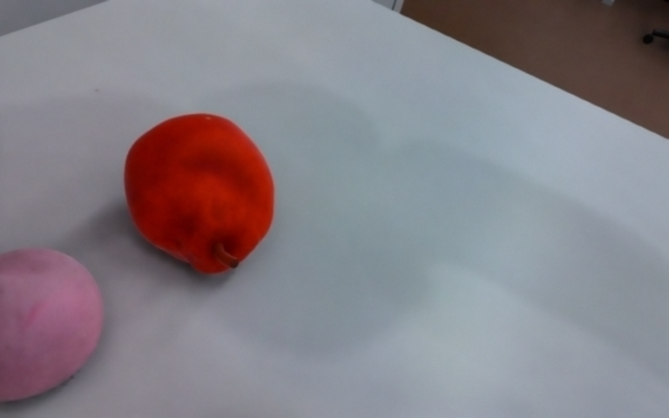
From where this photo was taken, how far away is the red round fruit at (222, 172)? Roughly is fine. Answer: The distance between the lens and the red round fruit at (222, 172) is 0.25 meters.
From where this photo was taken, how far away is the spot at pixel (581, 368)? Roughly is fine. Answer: The distance between the lens and the spot at pixel (581, 368) is 0.29 meters.
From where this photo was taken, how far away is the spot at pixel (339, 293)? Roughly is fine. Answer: The distance between the lens and the spot at pixel (339, 293) is 0.29 meters.
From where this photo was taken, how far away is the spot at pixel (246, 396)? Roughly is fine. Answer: The distance between the lens and the spot at pixel (246, 396) is 0.24 meters.
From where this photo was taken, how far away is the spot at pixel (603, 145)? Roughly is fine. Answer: The distance between the lens and the spot at pixel (603, 145) is 0.48 meters.
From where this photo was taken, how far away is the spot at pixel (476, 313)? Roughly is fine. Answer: The distance between the lens and the spot at pixel (476, 313) is 0.30 meters.
